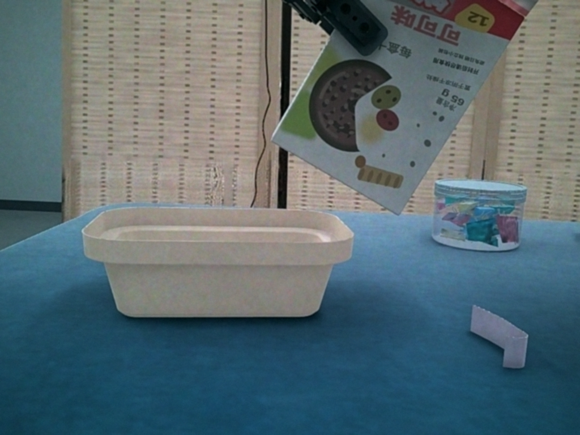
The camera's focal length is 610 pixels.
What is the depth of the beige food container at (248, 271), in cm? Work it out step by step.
Actual size ≈ 15.7 cm
Edge pixels: (100, 261), (343, 261)
Size in pixels = 343 − 100 = 243 px
Distance = focal length × actual size / size in pixels = 610 × 15.7 / 243 = 39.4 cm
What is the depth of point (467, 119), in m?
1.334
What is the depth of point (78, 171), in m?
1.385
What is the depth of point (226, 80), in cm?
134.5
